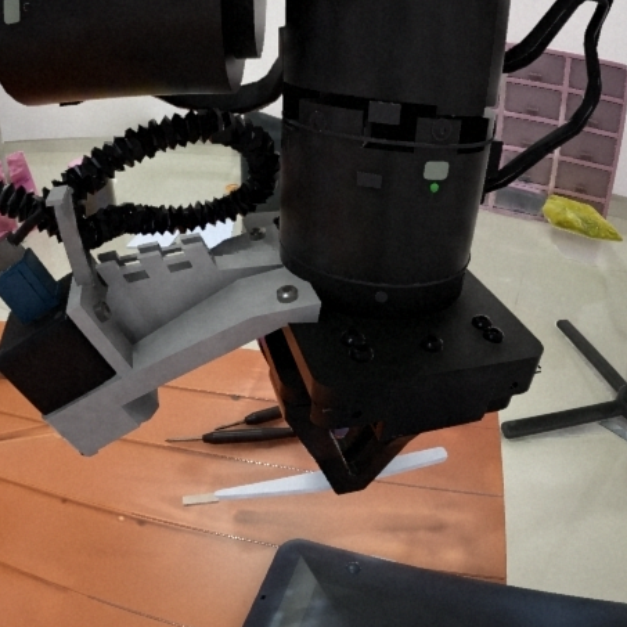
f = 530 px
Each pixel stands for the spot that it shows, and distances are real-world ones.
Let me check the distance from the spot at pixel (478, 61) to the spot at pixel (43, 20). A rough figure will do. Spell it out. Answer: ten centimetres
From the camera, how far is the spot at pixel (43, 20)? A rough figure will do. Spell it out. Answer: nine centimetres
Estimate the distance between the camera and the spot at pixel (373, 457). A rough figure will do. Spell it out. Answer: nineteen centimetres
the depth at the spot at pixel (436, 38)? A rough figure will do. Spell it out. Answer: ten centimetres
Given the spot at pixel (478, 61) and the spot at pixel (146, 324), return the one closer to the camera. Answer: the spot at pixel (478, 61)
